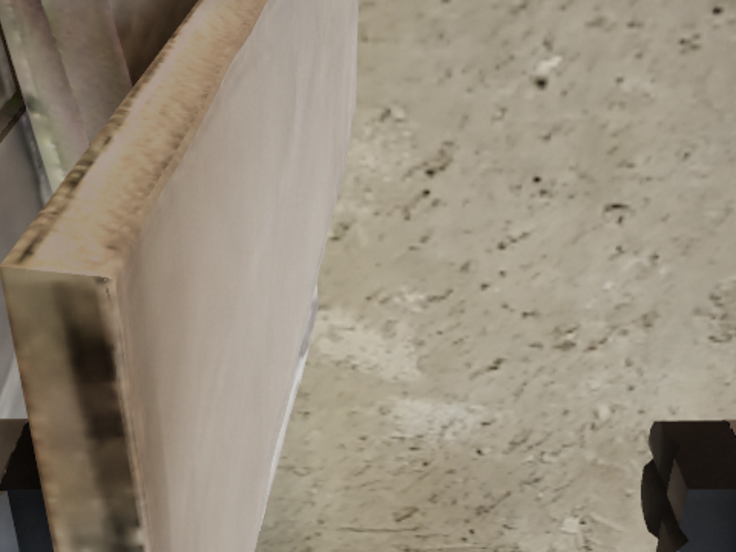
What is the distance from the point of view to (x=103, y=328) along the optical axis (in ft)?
0.377

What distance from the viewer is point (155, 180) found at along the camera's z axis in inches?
5.19

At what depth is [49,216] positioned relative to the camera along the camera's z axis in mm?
120

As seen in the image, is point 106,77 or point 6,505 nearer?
point 6,505

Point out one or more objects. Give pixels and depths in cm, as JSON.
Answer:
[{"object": "long rectangular slab", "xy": [200, 353], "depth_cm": 15.5}]

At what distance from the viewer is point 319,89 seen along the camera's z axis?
0.289 meters

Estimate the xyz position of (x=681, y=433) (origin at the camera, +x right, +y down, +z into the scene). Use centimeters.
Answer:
(4.3, 2.2, 14.9)

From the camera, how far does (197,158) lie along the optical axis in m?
0.148

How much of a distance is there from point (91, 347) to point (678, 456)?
79 mm

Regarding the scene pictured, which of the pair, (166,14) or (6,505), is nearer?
(6,505)

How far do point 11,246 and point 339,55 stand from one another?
0.502 ft

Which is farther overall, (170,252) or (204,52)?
(204,52)

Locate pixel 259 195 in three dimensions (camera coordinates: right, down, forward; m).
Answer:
(-0.020, -0.015, 0.201)

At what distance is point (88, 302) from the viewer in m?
0.113

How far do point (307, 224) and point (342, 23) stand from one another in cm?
9.6

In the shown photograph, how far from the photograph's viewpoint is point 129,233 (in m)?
0.120

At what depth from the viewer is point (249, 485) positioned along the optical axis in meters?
0.201

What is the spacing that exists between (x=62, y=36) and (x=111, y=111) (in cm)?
1.9
